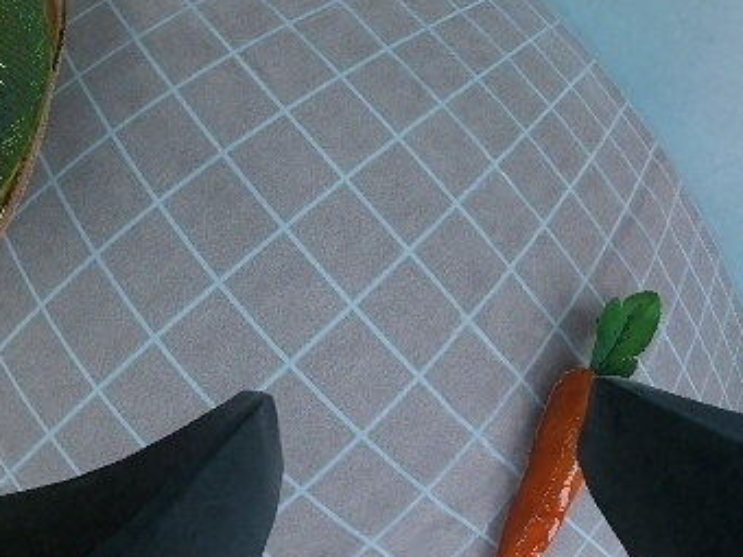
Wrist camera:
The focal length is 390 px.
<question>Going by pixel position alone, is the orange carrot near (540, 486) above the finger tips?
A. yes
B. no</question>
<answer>B</answer>
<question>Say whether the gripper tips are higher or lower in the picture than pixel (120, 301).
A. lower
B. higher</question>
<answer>A</answer>
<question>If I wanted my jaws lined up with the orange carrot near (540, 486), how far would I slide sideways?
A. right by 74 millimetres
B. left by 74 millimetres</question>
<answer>A</answer>
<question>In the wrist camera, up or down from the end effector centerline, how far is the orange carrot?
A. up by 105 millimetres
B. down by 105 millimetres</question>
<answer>B</answer>
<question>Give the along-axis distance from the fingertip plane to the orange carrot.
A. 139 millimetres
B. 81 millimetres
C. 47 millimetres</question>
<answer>B</answer>
